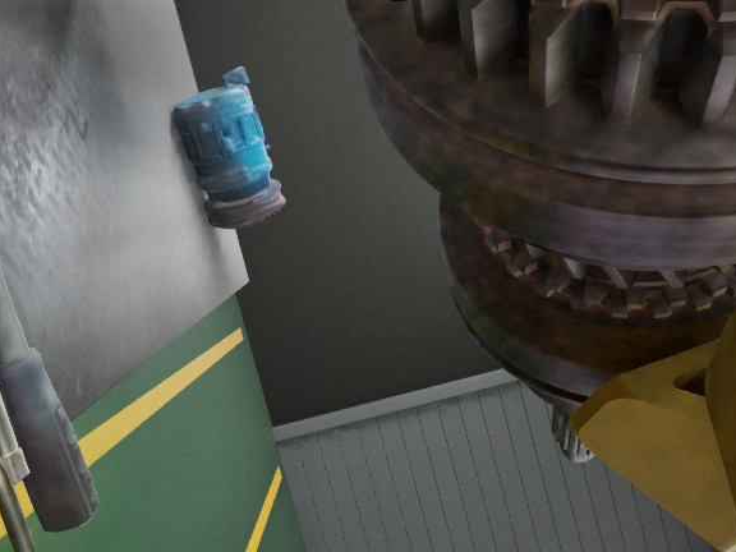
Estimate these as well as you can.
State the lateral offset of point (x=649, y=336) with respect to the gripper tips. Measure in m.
About 0.056 meters to the right.
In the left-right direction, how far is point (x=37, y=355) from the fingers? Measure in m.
0.154 meters to the left or so.
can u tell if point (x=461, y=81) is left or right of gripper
right
